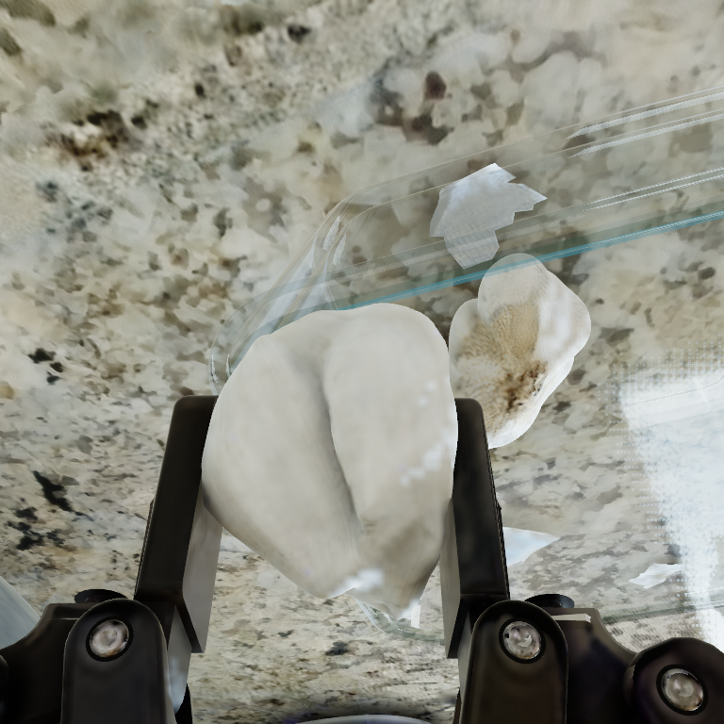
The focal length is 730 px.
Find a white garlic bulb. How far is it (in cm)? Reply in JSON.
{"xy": [283, 464], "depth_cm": 10.9}
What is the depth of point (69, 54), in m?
0.16
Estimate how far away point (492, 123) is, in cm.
17.5
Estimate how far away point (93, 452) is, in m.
0.27
